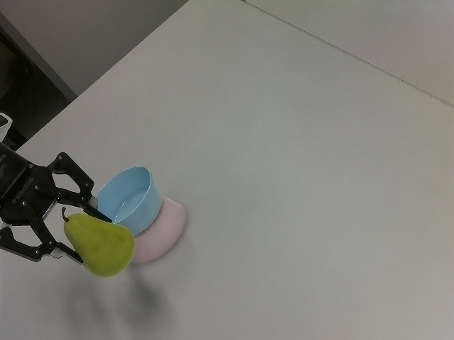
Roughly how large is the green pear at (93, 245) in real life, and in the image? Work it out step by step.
Real size: about 8.1 cm
Endpoints: (67, 237), (131, 258)
Size in the image = sqrt((131 - 67)^2 + (258 - 237)^2) = 67 px
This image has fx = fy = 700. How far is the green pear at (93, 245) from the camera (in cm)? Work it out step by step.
Distance = focal length * real size / size in the image = 700 * 8.1 / 67 = 84.6 cm
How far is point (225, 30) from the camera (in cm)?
145.8
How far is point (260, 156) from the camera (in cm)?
109.4
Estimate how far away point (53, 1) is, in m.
2.044
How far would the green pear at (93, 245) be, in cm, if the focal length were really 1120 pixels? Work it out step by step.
Distance = focal length * real size / size in the image = 1120 * 8.1 / 67 = 135.4 cm
